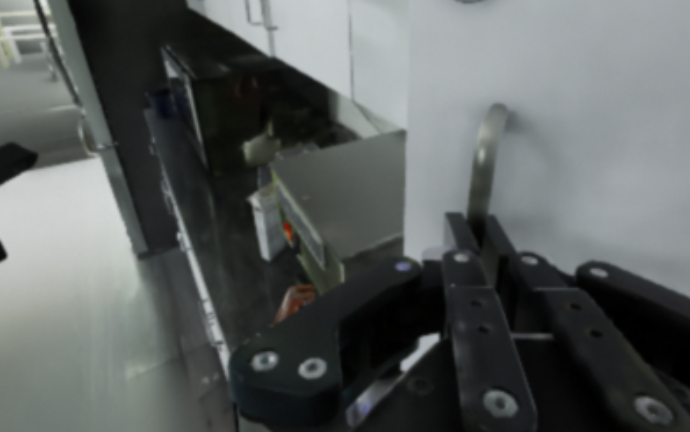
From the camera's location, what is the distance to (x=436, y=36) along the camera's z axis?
5.59 inches

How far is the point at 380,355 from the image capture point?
120 millimetres

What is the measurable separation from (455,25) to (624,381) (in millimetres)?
121

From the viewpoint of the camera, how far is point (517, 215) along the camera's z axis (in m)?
0.168

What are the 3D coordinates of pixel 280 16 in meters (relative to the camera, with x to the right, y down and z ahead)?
(-0.130, -0.466, 0.873)

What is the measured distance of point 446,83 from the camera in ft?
0.494

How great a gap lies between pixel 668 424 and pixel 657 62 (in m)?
0.110

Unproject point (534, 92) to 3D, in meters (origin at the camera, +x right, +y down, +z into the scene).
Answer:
(0.074, -0.048, 0.136)

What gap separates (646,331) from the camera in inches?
4.20

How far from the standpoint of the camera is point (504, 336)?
8.3cm

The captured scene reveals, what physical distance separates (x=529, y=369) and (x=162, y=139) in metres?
1.830

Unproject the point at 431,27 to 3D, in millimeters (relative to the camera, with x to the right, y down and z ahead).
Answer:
(36, -75, 141)

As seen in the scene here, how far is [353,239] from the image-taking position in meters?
0.389

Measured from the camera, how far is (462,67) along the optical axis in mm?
144

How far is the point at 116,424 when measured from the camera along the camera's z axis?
1735 millimetres

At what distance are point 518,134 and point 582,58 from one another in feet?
0.118

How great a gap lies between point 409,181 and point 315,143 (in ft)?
4.537

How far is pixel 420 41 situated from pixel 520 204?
81 mm
